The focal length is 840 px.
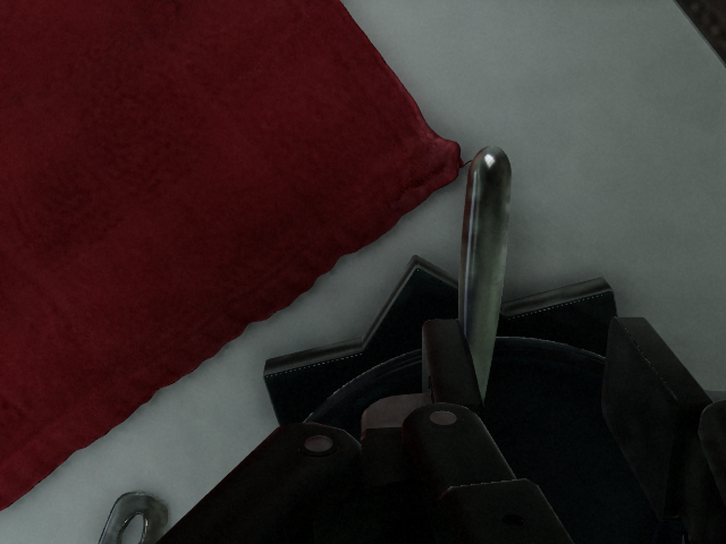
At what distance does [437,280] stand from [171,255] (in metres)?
0.074

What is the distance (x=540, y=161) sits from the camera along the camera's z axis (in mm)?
228

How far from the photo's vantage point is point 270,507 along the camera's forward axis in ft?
0.336

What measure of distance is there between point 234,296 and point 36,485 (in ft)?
0.308

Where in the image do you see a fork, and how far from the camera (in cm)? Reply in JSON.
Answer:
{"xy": [474, 245], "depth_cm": 18.8}

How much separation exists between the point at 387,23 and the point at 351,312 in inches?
3.21

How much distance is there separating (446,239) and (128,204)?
0.088 m

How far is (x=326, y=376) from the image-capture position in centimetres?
23.9

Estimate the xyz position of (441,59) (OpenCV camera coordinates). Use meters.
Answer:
(0.021, -0.055, 0.218)

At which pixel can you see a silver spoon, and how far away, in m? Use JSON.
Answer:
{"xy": [151, 525], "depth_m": 0.264}

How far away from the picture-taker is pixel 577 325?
0.234 meters

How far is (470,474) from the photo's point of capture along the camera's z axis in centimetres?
10.8

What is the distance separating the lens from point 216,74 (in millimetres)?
216

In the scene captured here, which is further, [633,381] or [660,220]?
[660,220]

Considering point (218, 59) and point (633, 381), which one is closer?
point (633, 381)

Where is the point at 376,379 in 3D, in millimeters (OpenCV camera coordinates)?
(3, 28, 215)

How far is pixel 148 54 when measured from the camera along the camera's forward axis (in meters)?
0.214

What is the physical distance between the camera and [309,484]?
0.107 metres

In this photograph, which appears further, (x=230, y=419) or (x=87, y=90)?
(x=230, y=419)
